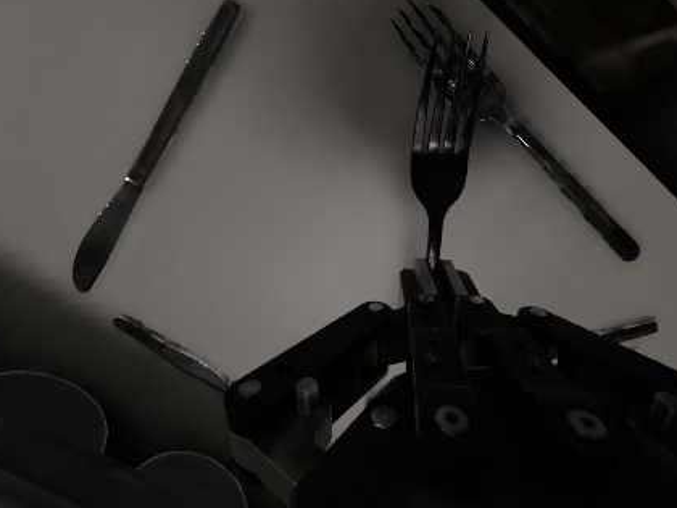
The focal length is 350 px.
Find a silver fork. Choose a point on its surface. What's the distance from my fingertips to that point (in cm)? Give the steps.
Where the fingertips would meet: at (430, 280), depth ≈ 16.7 cm
Silver fork: at (432, 179), depth ≈ 15.1 cm
Forward = object depth - fingertip depth = 15.1 - 16.7 = -1.6 cm
Right of the fingertips ≈ -0.1 cm
Down from the fingertips ≈ -4.5 cm
Straight-line distance = sqrt(forward^2 + right^2 + down^2) = sqrt((-1.6)^2 + (-0.1)^2 + (-4.5)^2) = 4.8 cm
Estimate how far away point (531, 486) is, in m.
0.06
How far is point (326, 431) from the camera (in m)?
0.09
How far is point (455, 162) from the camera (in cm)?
15.0
